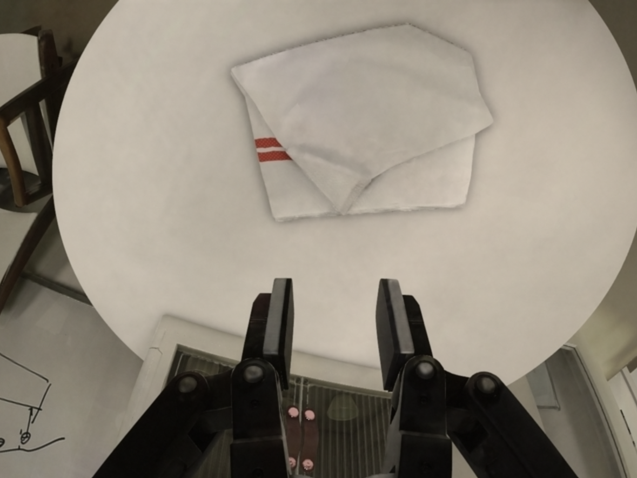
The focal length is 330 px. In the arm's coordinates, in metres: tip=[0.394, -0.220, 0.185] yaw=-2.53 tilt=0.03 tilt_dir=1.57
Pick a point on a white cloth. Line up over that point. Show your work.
White cloth: pixel (367, 93)
Where the gripper would land: (328, 134)
Offset right in the picture ≈ 0.035 m
Offset up in the picture ≈ 0.040 m
Picture right, in the arm's axes = (cos(yaw), sin(yaw)) = (cos(-2.53), sin(-2.53)) = (-0.819, -0.574)
Picture up, in the arm's axes = (-sin(yaw), cos(yaw)) = (0.574, -0.819)
Move = offset right × picture right + offset up × picture up = 0.035 × (-0.819, -0.574) + 0.040 × (0.574, -0.819) = (-0.006, -0.053) m
Goal = tip + move = (0.394, -0.220) + (-0.006, -0.053) = (0.388, -0.273) m
Length of the move = √((-0.006)² + (-0.053)²) = 0.053 m
Already lined up (within 0.02 m)? 0.053 ≥ 0.02, so no
